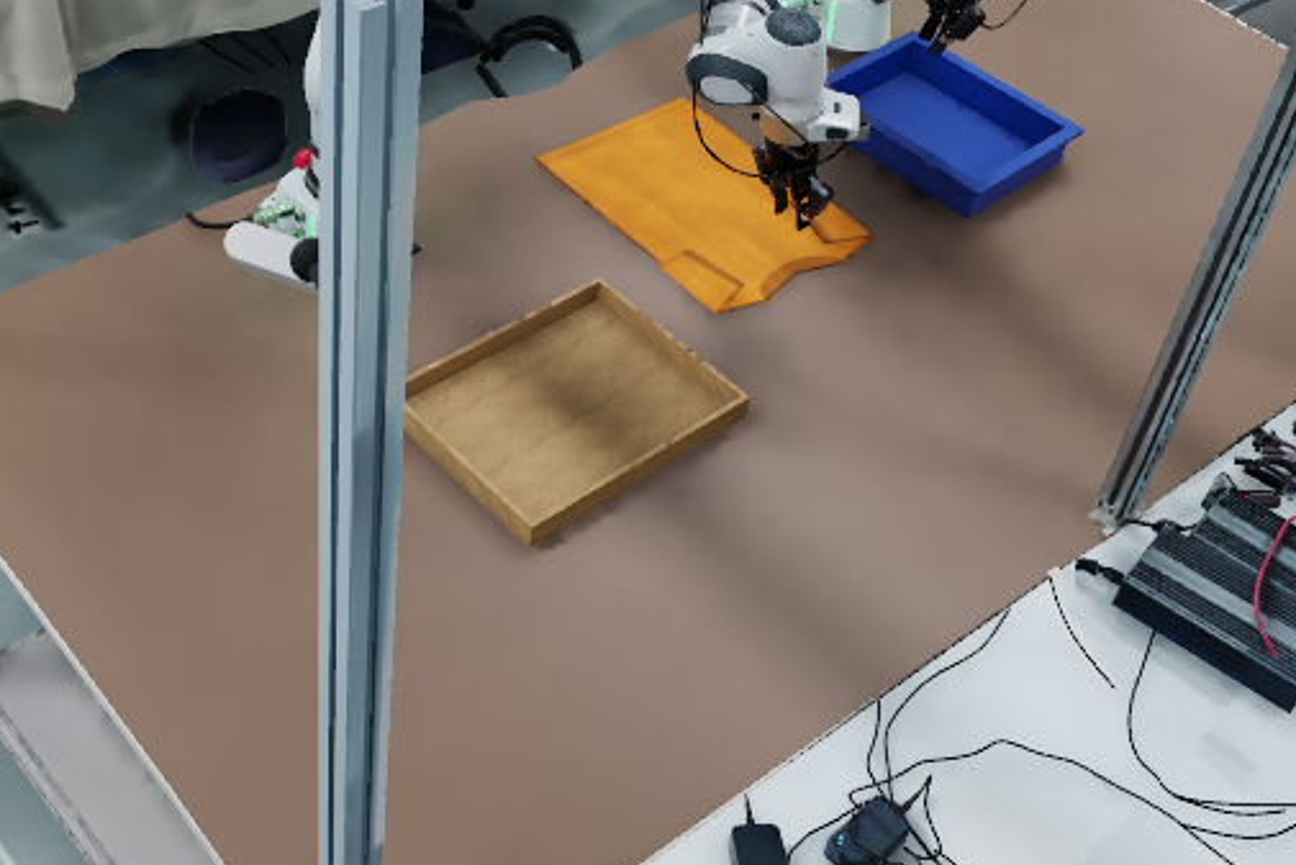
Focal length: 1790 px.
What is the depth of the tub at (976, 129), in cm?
287.0
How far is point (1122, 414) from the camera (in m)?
2.479
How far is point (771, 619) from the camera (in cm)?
216.7
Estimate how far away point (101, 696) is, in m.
2.016
